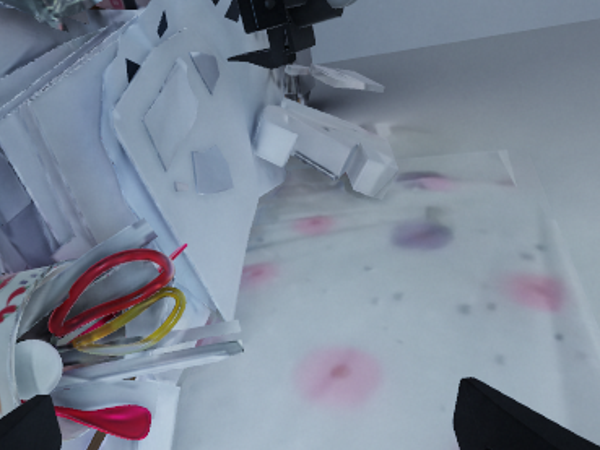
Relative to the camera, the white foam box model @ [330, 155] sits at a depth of 0.961m.
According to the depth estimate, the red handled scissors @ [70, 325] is 0.347m from the camera.
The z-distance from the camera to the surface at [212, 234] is 0.645m.
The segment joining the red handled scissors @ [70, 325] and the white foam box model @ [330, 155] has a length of 0.679m.
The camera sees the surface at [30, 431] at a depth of 0.095m.
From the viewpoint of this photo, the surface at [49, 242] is 0.436m away.
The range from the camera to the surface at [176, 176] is 0.569m.
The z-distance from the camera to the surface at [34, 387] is 0.307m.
